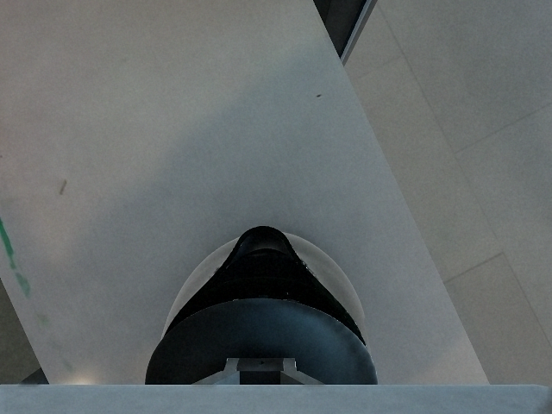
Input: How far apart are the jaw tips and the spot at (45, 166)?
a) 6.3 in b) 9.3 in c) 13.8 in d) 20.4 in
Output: c
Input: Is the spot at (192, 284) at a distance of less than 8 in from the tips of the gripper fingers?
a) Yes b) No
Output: a
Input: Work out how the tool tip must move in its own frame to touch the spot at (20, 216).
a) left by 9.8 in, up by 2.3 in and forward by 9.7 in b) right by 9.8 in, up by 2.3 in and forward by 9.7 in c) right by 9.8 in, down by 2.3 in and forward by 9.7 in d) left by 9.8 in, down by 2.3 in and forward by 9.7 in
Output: a
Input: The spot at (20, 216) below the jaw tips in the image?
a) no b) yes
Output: a
